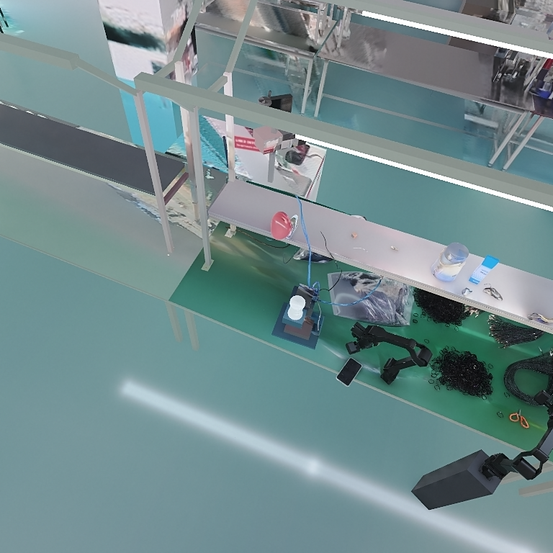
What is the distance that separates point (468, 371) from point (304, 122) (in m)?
1.72

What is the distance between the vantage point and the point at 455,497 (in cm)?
208.1

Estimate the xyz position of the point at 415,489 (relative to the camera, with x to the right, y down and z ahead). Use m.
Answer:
(0.878, 1.345, 2.405)

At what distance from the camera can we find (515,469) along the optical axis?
1.55 m

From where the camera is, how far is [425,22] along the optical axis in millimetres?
1749

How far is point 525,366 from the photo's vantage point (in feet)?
7.19

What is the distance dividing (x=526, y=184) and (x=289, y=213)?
1.28 metres

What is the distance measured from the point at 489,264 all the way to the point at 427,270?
0.948ft

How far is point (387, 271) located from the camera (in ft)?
6.51

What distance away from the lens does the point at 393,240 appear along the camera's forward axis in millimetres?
2115

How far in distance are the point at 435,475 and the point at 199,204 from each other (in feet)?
6.84

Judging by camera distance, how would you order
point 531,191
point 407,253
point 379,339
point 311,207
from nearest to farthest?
point 531,191
point 379,339
point 407,253
point 311,207

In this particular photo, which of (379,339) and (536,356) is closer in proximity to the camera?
(379,339)

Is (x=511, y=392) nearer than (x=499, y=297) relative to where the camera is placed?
No

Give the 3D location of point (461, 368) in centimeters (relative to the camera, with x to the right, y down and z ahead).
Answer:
(102.6, 50.8, 211.3)

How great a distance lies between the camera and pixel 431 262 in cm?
204.5

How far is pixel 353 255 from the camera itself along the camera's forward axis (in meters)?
2.02
